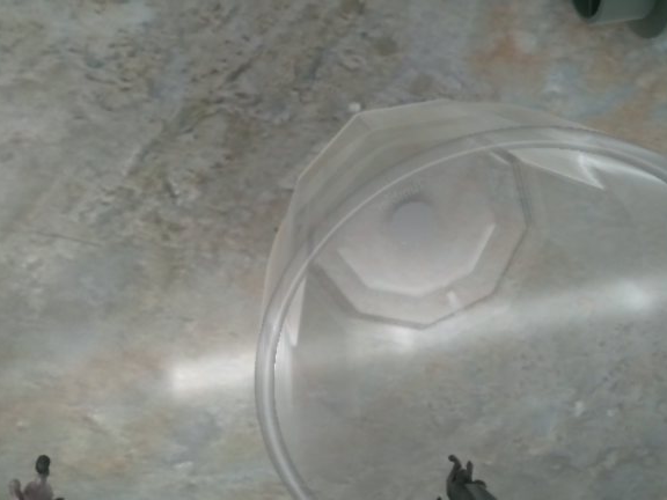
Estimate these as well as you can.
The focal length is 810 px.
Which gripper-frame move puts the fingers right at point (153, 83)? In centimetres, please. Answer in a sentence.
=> The gripper-frame move from the fingertips to point (153, 83) is 2 cm left, 2 cm up and 13 cm forward.
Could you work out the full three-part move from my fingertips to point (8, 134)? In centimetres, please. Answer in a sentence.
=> The end effector reaches point (8, 134) with its fingertips after moving 6 cm left, 1 cm up and 13 cm forward.
